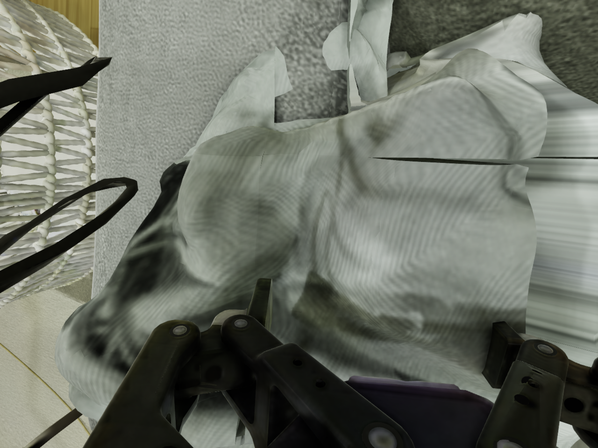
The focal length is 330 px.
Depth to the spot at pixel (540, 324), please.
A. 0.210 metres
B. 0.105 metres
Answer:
A. 0.210 metres
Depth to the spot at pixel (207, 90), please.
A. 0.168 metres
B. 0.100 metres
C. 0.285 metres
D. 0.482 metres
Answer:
C. 0.285 metres
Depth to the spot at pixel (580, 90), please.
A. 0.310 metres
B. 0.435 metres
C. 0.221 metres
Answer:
A. 0.310 metres
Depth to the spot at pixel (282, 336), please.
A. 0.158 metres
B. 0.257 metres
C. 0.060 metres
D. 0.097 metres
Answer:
A. 0.158 metres
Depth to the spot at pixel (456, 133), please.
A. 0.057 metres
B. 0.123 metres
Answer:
B. 0.123 metres
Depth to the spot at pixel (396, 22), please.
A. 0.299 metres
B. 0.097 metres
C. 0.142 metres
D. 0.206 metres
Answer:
A. 0.299 metres
